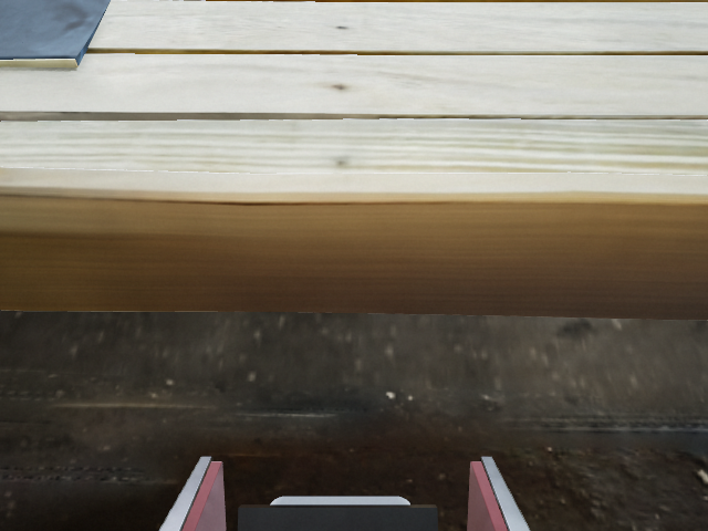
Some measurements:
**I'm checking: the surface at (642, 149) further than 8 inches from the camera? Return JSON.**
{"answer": true}

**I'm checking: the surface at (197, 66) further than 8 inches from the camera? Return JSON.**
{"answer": true}

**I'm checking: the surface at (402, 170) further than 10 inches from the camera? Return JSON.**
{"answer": true}

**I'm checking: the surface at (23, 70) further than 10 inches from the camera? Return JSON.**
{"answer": true}

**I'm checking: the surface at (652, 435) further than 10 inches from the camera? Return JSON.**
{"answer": true}

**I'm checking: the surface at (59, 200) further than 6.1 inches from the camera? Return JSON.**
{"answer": true}

